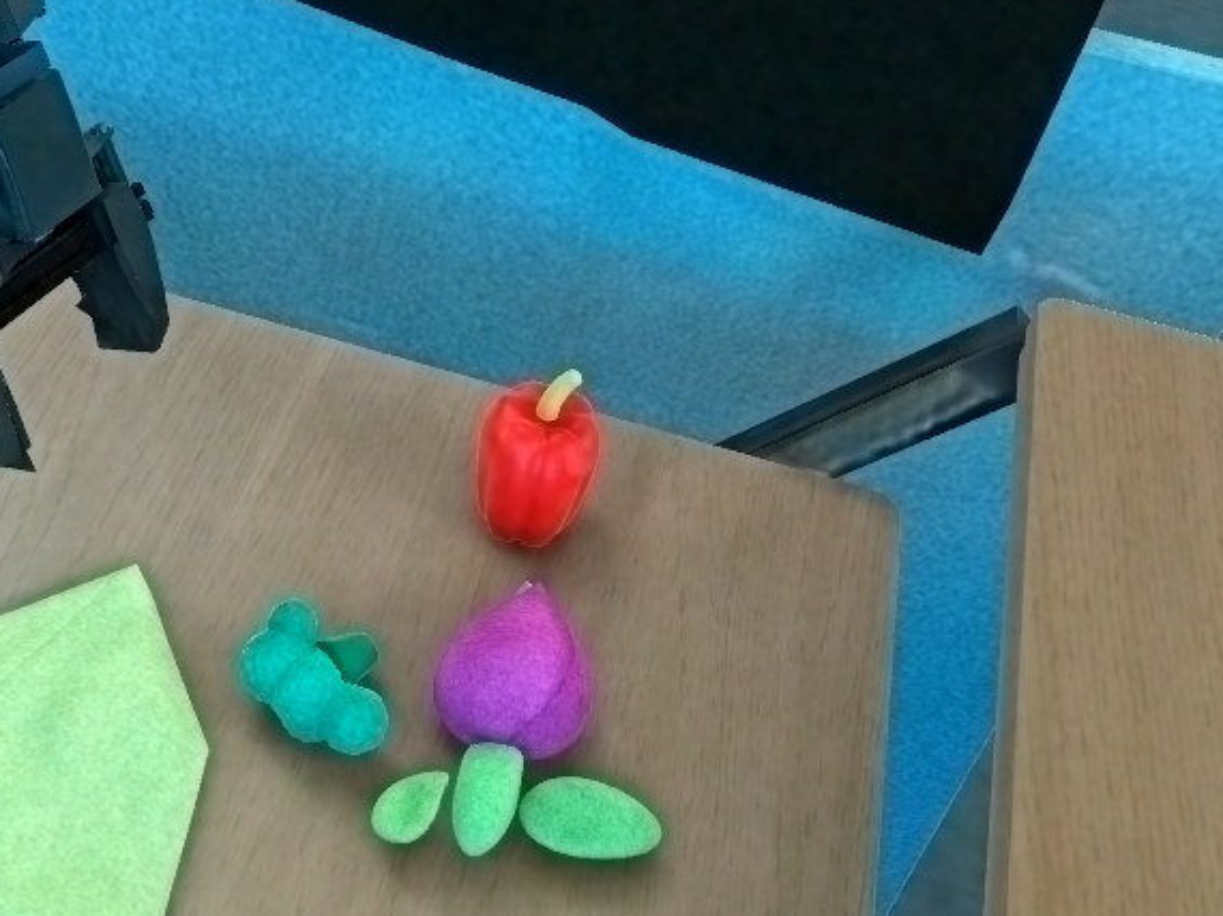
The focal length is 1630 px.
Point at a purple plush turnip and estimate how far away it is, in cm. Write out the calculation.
Location: (509, 717)
Edge pixels: (438, 668), (552, 754)
Size in the image = √((552 - 438)² + (754 - 668)²) = 143 px
Actual size ≈ 4.9 cm
Distance = focal length × actual size / size in the image = 1630 × 4.9 / 143 = 55.9 cm
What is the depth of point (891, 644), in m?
0.641
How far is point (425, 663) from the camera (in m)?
0.606
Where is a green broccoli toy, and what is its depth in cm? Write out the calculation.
Location: (299, 685)
Edge pixels: (248, 643), (385, 714)
Size in the image = √((385 - 248)² + (714 - 643)²) = 154 px
Actual size ≈ 5.3 cm
Distance = focal length × actual size / size in the image = 1630 × 5.3 / 154 = 56.1 cm
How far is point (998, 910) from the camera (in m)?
0.443
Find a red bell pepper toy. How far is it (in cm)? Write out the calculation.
Location: (548, 423)
Edge pixels: (538, 382), (538, 546)
Size in the image = 546 - 382 = 164 px
Actual size ≈ 6.5 cm
Distance = focal length × actual size / size in the image = 1630 × 6.5 / 164 = 64.6 cm
